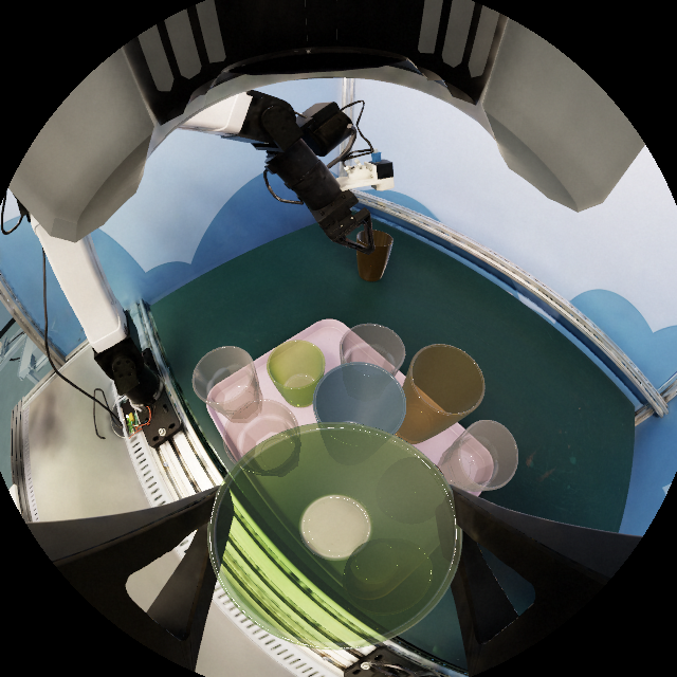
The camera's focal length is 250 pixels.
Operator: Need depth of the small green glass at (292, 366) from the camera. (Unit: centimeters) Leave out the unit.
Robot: 36.3
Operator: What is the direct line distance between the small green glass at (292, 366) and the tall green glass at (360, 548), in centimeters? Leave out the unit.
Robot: 26.4
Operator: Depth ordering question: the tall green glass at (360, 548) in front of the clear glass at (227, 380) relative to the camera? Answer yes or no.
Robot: yes
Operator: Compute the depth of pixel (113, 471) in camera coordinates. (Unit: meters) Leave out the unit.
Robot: 0.249
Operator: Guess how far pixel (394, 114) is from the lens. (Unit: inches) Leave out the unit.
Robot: 19.2
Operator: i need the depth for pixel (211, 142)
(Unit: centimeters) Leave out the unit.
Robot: 40.1
